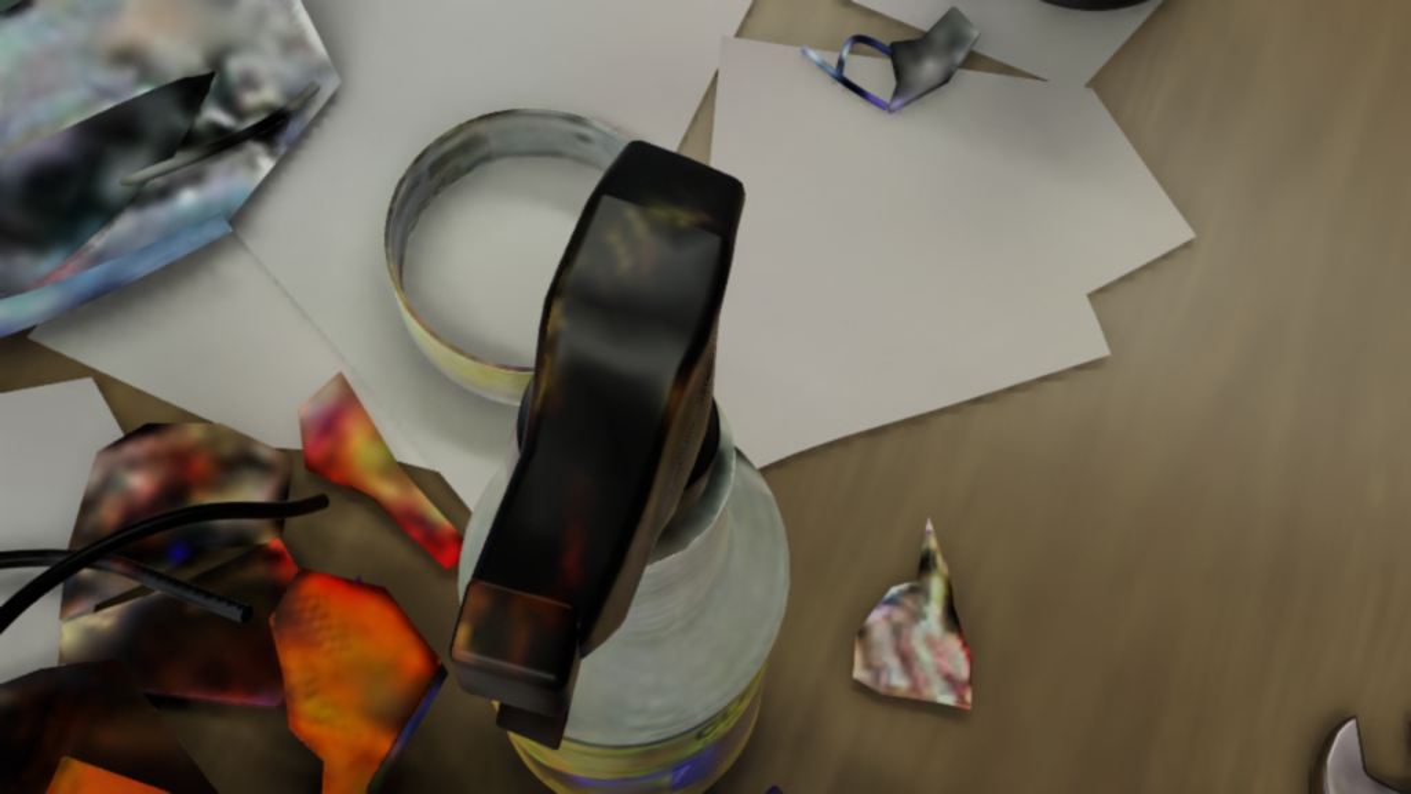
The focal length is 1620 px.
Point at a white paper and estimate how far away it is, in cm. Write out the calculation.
Location: (259, 353)
Edge pixels: (223, 424), (285, 288)
Apparent size = √((285 − 223)² + (424 − 288)²) = 149 px
Real size ≈ 4.5 cm
Distance = focal length × real size / apparent size = 1620 × 4.5 / 149 = 48.9 cm
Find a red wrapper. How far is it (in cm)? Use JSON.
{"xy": [332, 441], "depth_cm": 45.5}
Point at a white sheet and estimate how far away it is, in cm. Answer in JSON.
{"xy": [875, 328], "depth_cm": 48.3}
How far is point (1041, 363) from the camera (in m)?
0.48
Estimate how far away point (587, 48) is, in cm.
51.1
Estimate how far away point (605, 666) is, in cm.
30.4
